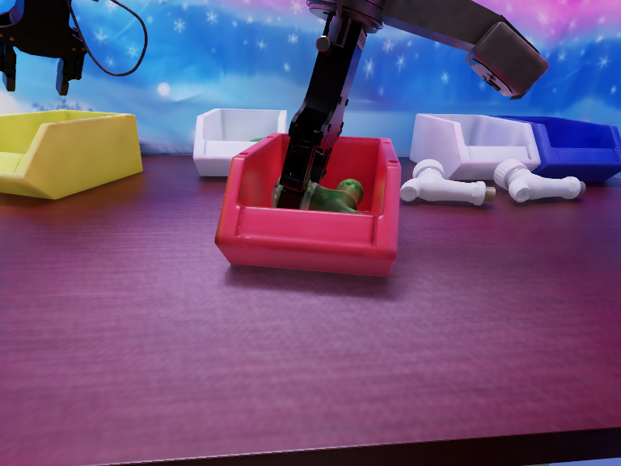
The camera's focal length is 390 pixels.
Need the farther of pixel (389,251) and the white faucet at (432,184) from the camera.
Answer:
the white faucet at (432,184)
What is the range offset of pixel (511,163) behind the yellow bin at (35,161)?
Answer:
4.0 in
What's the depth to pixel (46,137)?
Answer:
16.2 in
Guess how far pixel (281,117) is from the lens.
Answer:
21.3 in
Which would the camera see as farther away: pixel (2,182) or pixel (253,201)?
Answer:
pixel (2,182)
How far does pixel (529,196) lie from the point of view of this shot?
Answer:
18.1 in
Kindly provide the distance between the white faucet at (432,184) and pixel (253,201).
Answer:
9.2 in
